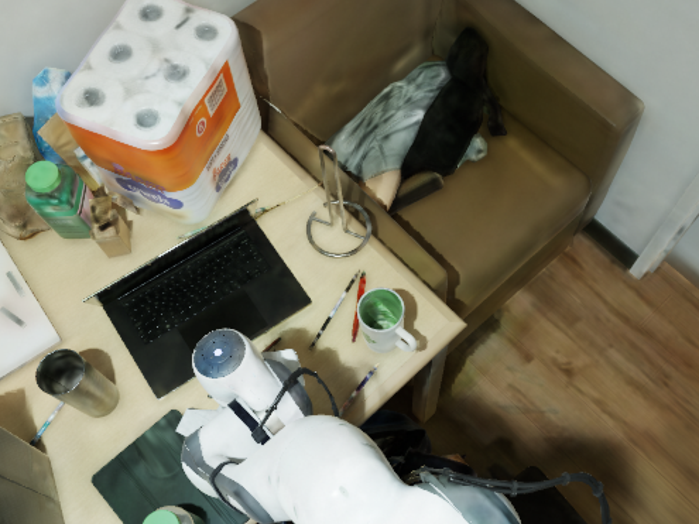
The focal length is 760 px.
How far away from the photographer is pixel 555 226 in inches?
77.20

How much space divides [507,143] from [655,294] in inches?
28.80

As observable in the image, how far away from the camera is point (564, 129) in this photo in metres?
1.93

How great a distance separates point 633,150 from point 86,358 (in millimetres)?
1404

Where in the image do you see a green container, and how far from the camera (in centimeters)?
(68, 208), 150.1 centimeters

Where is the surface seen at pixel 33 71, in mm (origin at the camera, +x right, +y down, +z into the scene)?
(-611, -370, 1545)

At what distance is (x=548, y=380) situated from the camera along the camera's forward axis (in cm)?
221.0

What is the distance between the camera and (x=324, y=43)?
183.4 cm

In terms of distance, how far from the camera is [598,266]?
7.708ft

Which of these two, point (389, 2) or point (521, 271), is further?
point (521, 271)

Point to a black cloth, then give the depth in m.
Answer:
(455, 126), 1.952 m

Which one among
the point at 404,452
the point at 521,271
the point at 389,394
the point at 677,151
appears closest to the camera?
the point at 404,452

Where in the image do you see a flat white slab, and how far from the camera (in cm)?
(7, 334), 153.3 cm

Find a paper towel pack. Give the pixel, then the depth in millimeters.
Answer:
[153,61], 1429 millimeters

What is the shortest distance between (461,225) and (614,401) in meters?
0.75

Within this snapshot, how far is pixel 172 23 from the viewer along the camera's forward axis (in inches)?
57.69

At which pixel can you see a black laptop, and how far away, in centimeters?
[246, 290], 153.8 centimeters

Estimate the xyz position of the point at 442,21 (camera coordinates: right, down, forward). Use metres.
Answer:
(0.257, -0.658, 2.084)

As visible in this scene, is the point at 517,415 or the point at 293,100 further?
the point at 517,415

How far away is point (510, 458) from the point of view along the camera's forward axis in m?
2.13

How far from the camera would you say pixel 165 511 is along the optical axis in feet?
3.99

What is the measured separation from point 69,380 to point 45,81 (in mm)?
564
